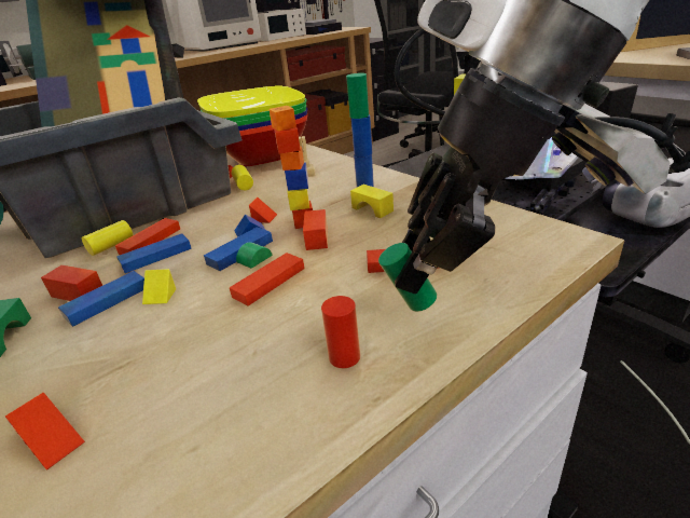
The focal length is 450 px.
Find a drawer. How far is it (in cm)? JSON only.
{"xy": [552, 416], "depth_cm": 58.3}
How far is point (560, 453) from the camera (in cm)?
68.0
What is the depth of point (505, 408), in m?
0.49
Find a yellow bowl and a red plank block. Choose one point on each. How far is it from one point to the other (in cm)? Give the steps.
Yellow bowl: at (209, 105), depth ≈ 94.3 cm
Red plank block: at (270, 282), depth ≈ 51.0 cm
Difference across the image ≈ 40.3 cm
Depth difference = 94.3 - 51.0 = 43.3 cm
Total distance = sqrt(difference across the image^2 + depth difference^2) = sqrt(40.3^2 + 43.3^2) = 59.2 cm
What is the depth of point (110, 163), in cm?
63.8
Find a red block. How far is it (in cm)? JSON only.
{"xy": [58, 434], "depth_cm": 35.6}
